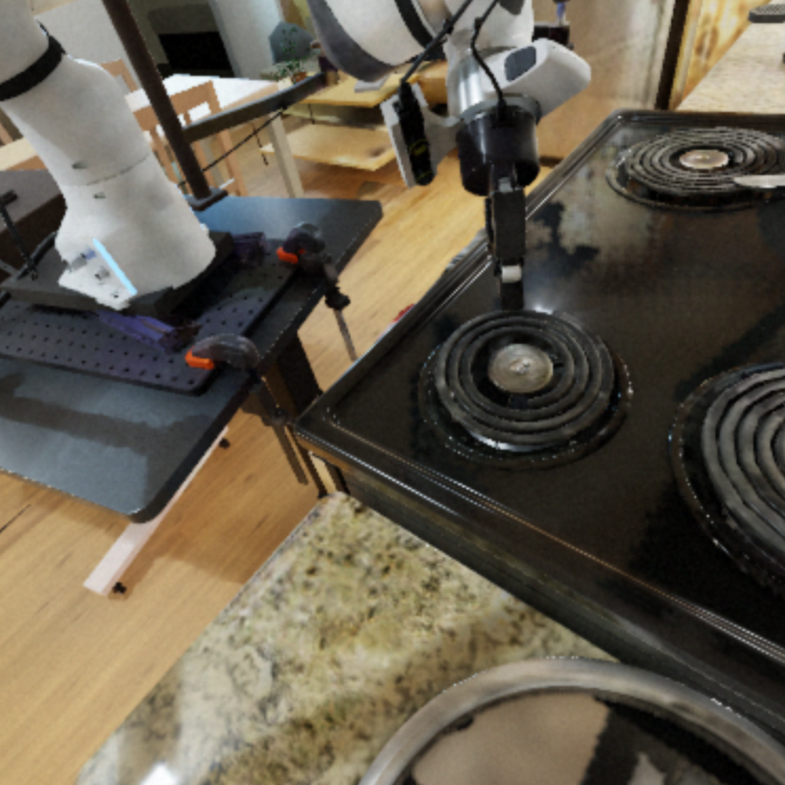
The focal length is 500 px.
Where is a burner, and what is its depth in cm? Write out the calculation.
Location: (522, 372)
Opposite edges: (438, 391), (611, 362)
Size in the image = sqrt((611 - 438)^2 + (391 - 362)^2) = 175 px
Real size ≈ 14.6 cm
Distance from the camera = focal length * real size / size in the image = 500 * 14.6 / 175 = 41.7 cm
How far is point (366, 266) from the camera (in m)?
2.372
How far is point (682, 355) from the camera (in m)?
0.437
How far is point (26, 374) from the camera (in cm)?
66.2
